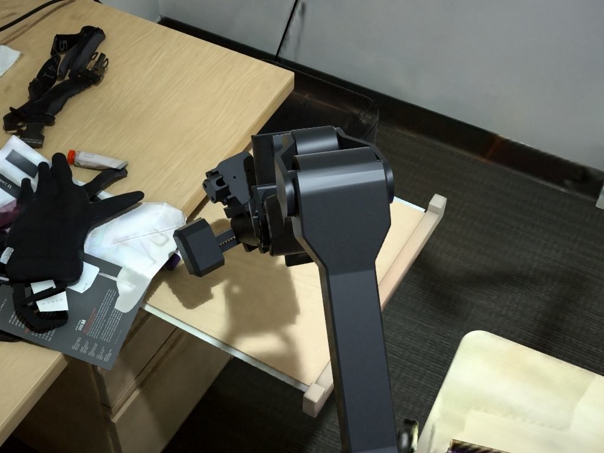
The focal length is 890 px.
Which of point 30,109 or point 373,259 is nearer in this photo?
point 373,259

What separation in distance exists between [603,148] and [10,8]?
54.11 inches

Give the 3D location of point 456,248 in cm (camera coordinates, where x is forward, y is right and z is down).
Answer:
(212.3, 37.0, 5.3)

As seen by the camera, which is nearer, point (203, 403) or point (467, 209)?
point (203, 403)

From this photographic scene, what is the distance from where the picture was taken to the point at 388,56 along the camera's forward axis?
7.302ft

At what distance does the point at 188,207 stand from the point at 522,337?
3.420 ft

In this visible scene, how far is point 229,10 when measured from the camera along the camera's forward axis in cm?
237.5

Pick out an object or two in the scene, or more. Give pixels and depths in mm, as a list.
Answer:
- black strap (47, 102): 1265 mm
- black glove (41, 219): 1081 mm

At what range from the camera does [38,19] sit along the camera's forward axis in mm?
1417

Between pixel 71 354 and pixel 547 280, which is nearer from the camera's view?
pixel 71 354

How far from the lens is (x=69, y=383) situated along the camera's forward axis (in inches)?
55.73

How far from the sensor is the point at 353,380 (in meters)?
0.666

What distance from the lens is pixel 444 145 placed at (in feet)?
7.670

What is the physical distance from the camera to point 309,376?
1090 millimetres

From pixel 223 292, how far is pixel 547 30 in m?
1.148

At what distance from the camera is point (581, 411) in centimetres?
92.6

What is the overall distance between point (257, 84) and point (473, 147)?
1.091 meters

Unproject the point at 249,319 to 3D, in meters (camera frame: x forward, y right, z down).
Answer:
(1.142, -0.067, 0.120)
